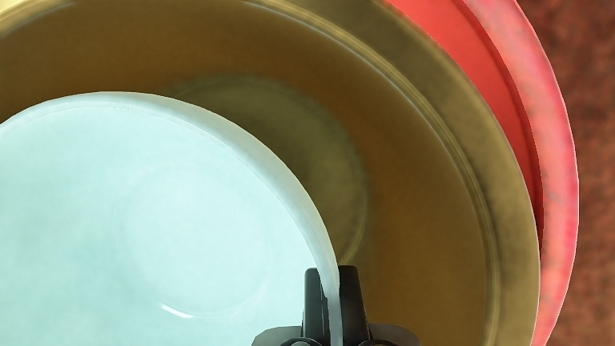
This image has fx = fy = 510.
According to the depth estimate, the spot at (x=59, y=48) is sixteen centimetres from the camera.
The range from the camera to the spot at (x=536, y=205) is fifteen centimetres.
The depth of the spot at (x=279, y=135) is twenty-two centimetres.
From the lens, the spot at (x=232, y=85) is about twenty-one centimetres away.
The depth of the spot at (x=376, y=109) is eighteen centimetres.
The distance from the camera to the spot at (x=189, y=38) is eighteen centimetres.
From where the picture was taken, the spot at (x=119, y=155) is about eighteen centimetres away.
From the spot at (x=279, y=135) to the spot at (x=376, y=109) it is five centimetres.
